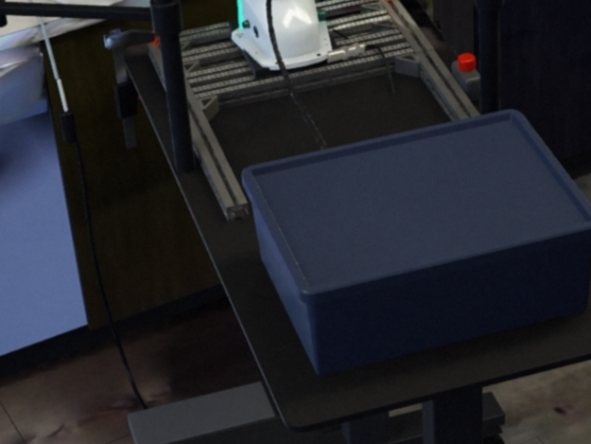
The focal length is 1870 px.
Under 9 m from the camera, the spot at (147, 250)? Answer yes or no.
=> Yes.
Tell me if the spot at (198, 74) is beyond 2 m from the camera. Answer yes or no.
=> Yes.
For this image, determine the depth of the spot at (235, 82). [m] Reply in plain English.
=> The camera is 3.48 m from the spot at (235, 82).
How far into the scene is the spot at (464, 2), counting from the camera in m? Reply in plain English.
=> I'd estimate 4.07 m.
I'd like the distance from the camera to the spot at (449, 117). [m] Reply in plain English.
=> Estimated at 3.40 m.
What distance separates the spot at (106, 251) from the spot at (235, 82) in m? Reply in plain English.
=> Best guess: 0.64 m.
